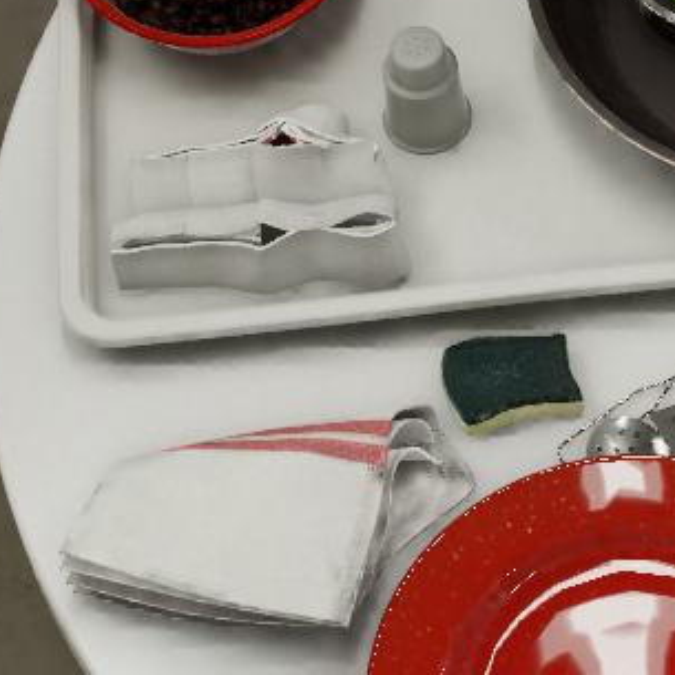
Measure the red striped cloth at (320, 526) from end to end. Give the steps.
Real size ≈ 19.7 cm
Endpoints: (68, 570), (460, 502)
Size in pixels = √((460 − 68)² + (570 − 502)²) = 398 px
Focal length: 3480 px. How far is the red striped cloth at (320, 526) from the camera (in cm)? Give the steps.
Depth = focal length × real size ÷ size in pixels = 3480 × 19.7 ÷ 398 = 172.3 cm
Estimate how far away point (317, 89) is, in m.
1.892
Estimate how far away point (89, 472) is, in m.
1.771
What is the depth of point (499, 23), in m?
1.914
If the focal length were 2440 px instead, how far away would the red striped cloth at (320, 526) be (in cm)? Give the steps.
Depth = focal length × real size ÷ size in pixels = 2440 × 19.7 ÷ 398 = 120.8 cm
